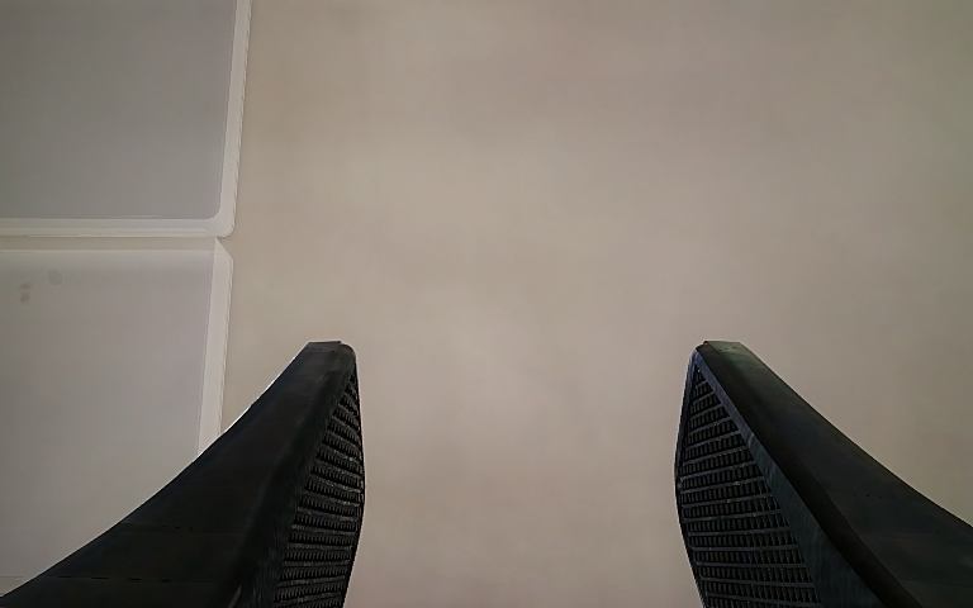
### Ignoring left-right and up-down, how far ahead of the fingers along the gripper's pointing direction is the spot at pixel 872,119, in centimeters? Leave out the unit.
16.1

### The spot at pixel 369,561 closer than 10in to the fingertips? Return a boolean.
True

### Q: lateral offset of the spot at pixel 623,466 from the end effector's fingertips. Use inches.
right: 1.2

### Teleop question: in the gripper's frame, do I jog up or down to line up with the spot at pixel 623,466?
down

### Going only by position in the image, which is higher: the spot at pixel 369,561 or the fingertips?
The fingertips

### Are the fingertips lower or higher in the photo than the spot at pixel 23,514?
Higher

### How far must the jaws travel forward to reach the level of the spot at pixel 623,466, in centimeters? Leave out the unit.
9.3

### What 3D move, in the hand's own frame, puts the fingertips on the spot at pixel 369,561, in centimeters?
left: 3.4, down: 10.4, forward: 7.6

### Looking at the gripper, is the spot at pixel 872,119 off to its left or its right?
right

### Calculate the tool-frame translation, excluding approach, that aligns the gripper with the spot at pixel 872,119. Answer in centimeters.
right: 10.4, down: 1.8

